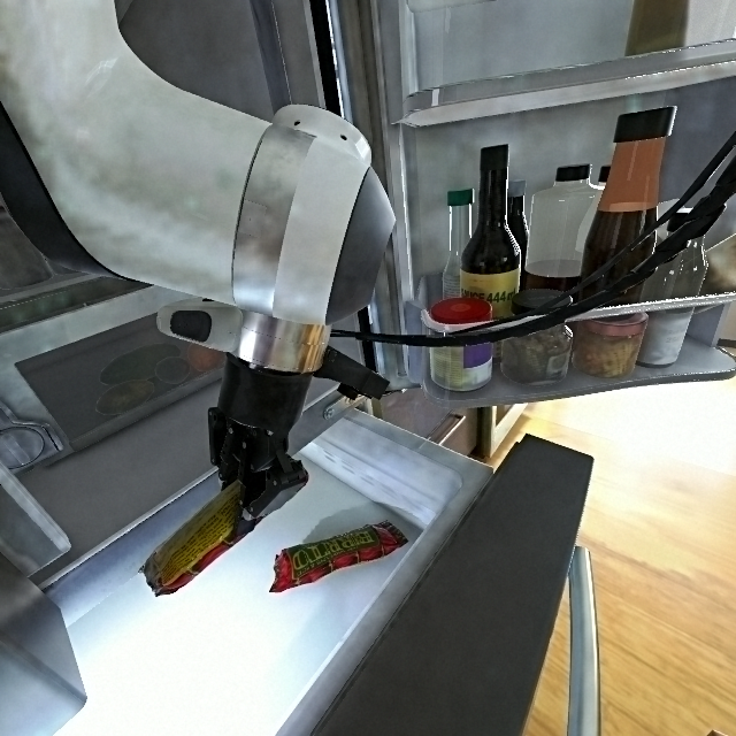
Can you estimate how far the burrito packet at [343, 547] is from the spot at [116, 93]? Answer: 475 millimeters
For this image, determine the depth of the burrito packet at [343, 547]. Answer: 462 millimeters
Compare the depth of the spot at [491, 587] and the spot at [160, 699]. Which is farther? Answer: the spot at [160, 699]
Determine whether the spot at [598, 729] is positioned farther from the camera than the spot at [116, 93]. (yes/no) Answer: yes
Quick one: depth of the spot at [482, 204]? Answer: 367 millimeters
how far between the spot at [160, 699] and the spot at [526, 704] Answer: 395 millimeters
